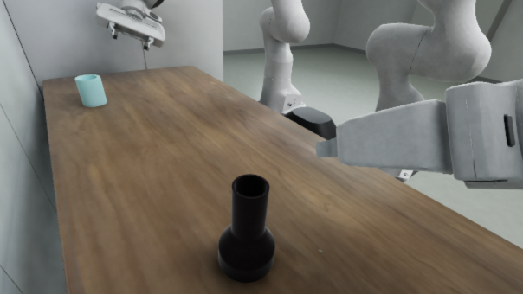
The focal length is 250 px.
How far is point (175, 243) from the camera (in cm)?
37.2
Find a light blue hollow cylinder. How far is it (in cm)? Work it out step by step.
Pixel: (92, 92)
Endpoints: (86, 74), (95, 106)
Size in pixels = sqrt((95 - 86)^2 + (106 - 74)^2) = 33 px
Physical size ≈ 10.0 cm
Distance = focal length * physical size / size in pixels = 250 * 10.0 / 33 = 75.8 cm
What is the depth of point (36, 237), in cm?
58.4
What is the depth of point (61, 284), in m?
0.651
